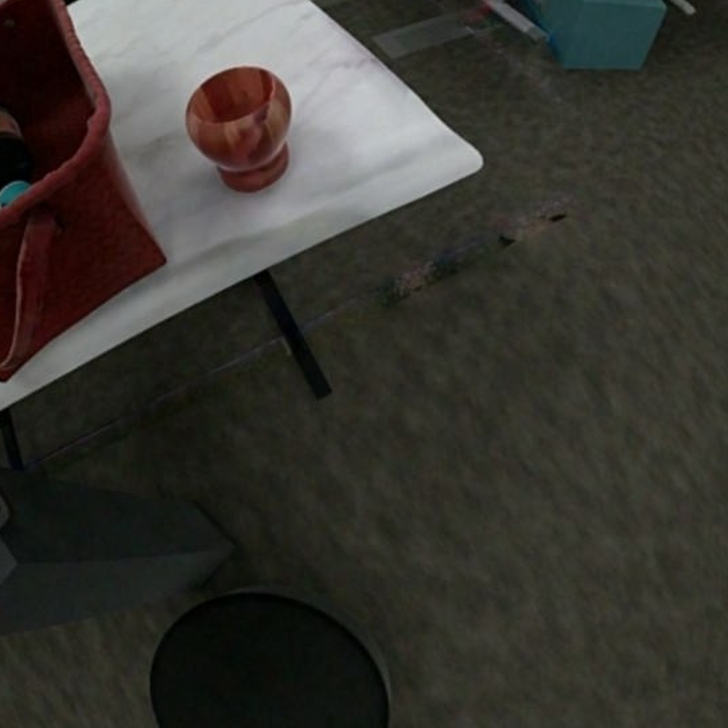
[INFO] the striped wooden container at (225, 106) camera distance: 43.8 centimetres.
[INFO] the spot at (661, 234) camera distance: 123.3 centimetres.
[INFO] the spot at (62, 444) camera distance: 114.8 centimetres.
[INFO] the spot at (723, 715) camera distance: 84.5 centimetres.
